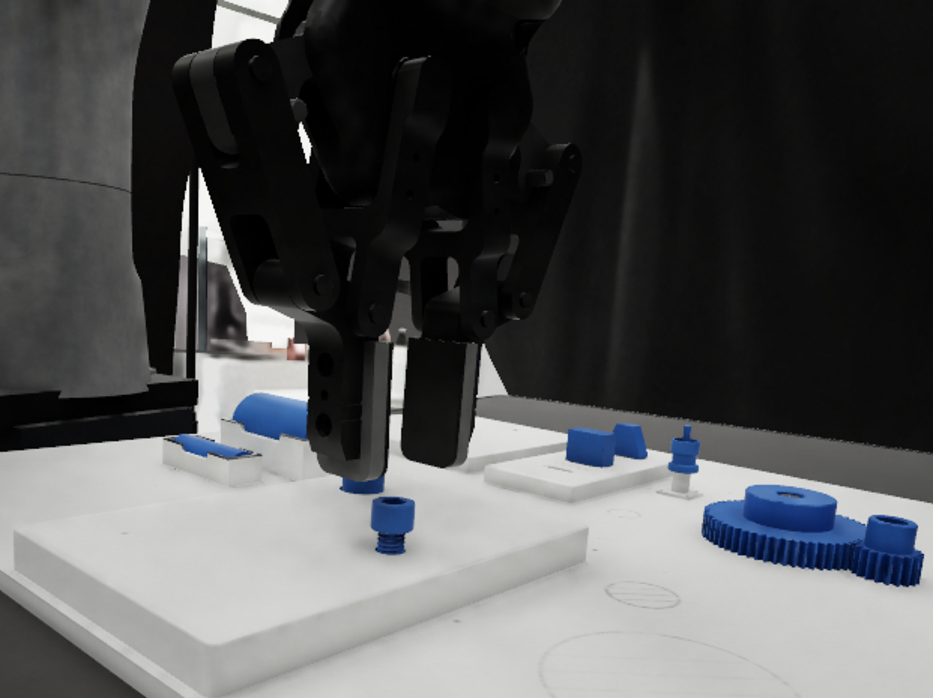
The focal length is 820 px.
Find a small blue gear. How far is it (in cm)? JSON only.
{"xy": [890, 557], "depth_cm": 28.0}
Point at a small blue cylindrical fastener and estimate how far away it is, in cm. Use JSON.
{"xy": [391, 517], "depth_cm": 23.3}
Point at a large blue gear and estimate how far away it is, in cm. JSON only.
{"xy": [815, 532], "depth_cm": 30.6}
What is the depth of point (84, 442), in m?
0.540
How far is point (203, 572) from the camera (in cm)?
21.2
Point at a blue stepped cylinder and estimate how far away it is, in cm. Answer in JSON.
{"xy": [684, 458], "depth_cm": 38.9}
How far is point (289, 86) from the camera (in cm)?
18.5
